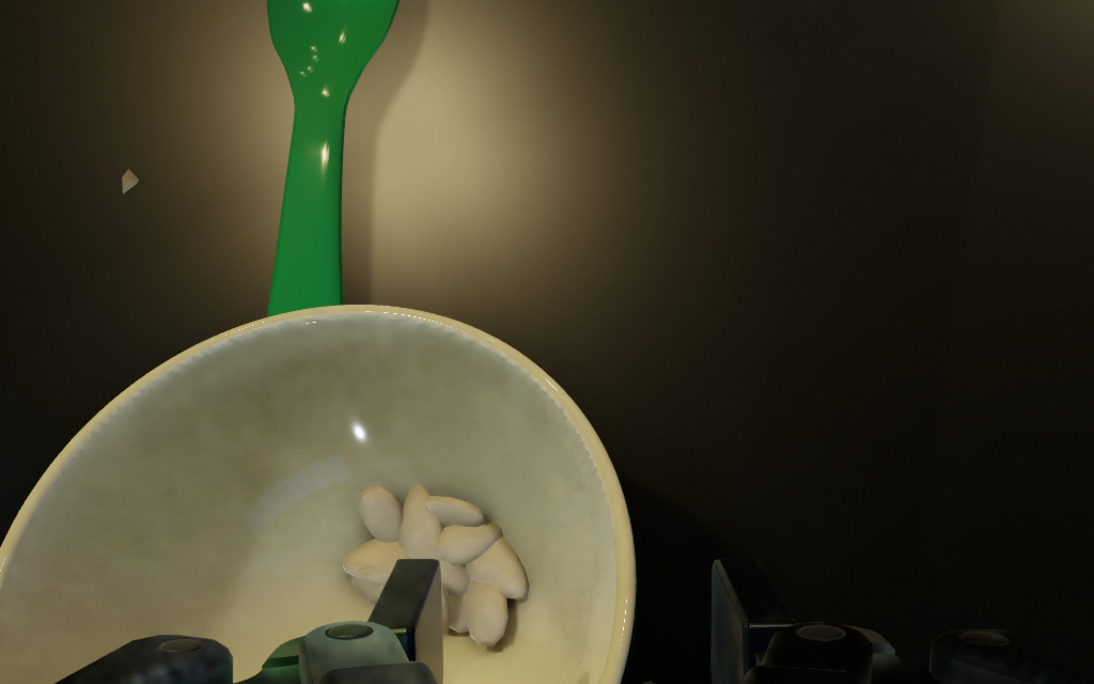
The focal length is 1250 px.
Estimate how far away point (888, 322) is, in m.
0.257
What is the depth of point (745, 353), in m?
0.263
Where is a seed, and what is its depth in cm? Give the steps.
Pixel: (502, 557)
Opposite edges: (484, 553), (519, 599)
Apparent size = √((519 − 484)² + (599 − 553)²) = 58 px
Real size ≈ 1.2 cm
Distance from the camera = focal length × real size / apparent size = 1250 × 1.2 / 58 = 25.9 cm
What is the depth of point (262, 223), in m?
0.297
